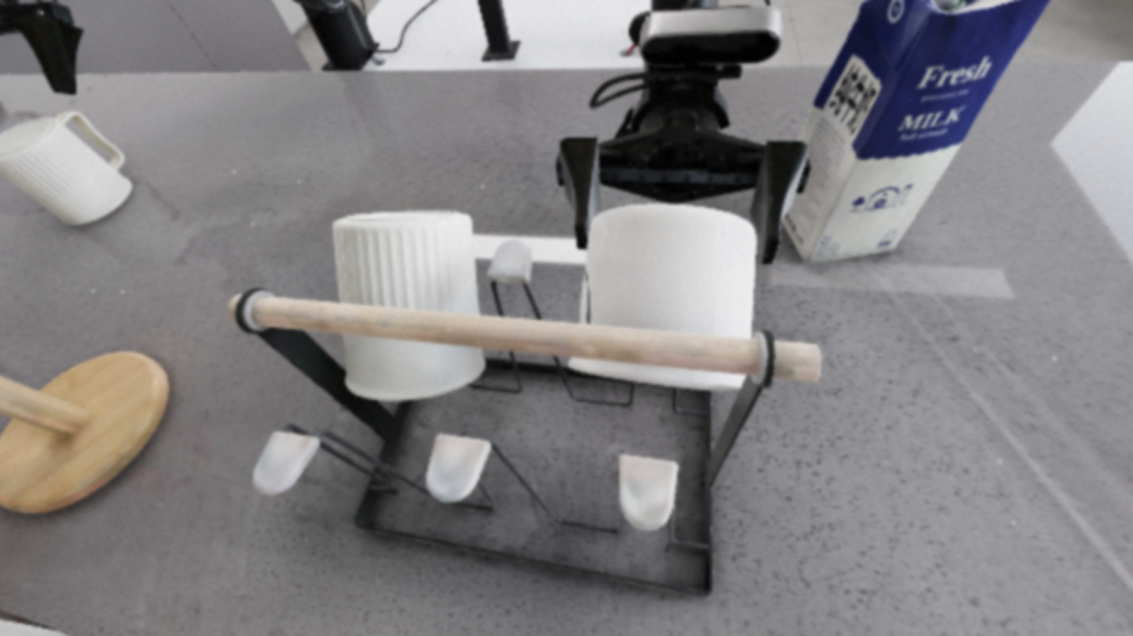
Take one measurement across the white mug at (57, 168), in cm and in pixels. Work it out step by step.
True size ~ 10.8 cm
Edge pixels: (35, 198), (92, 124)
Size in pixels = sqrt((92 - 35)**2 + (198 - 124)**2) = 93 px
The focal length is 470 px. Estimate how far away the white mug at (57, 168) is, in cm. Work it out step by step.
Depth = focal length * true size / size in pixels = 470 * 10.8 / 93 = 54.6 cm
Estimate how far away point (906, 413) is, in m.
0.316
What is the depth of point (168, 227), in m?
0.540
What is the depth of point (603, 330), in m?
0.181
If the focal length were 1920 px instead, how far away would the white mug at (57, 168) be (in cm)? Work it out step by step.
Depth = focal length * true size / size in pixels = 1920 * 10.8 / 93 = 223.0 cm
